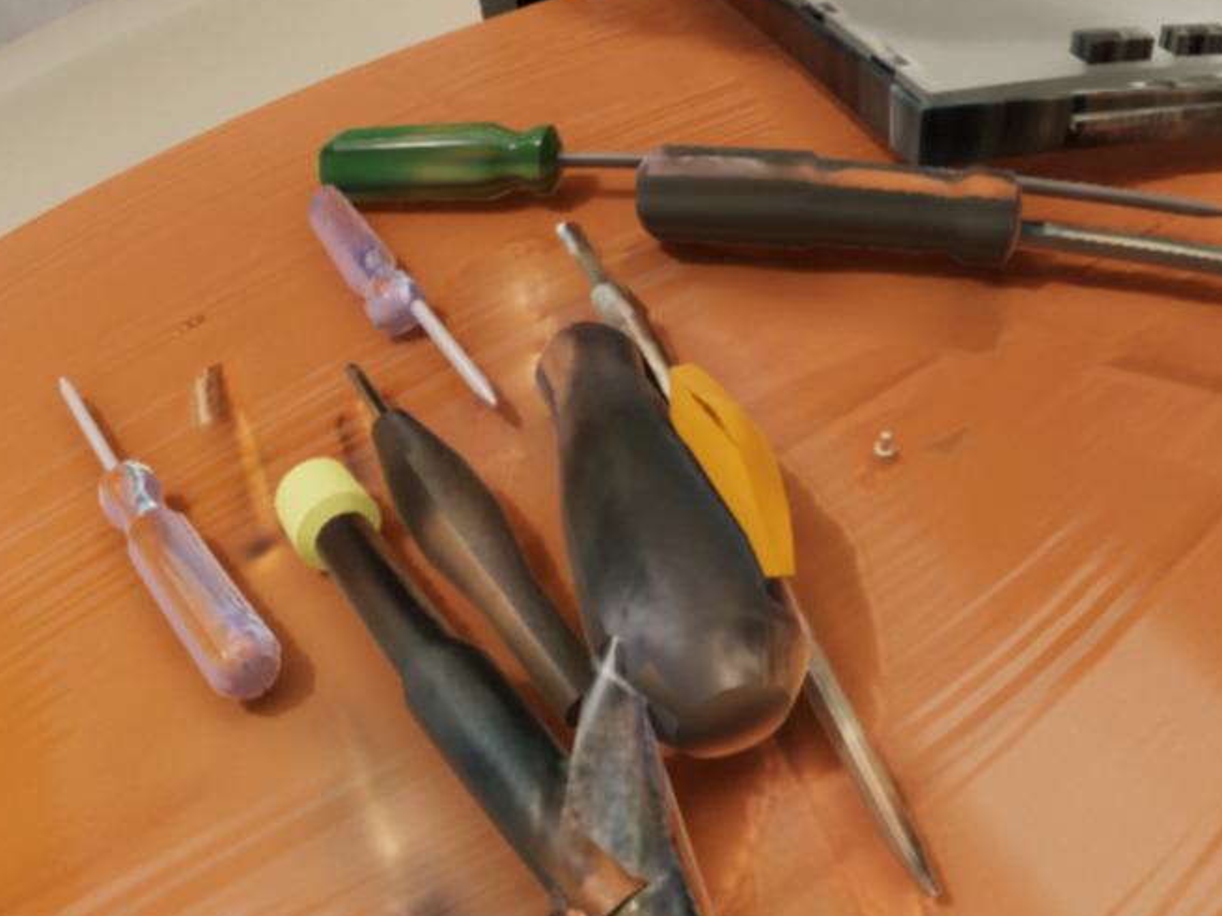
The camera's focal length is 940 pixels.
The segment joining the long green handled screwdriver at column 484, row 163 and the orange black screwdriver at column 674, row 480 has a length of 4.6 inches.
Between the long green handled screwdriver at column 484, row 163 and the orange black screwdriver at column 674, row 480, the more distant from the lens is the long green handled screwdriver.
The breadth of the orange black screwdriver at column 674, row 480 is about 1.1 inches.
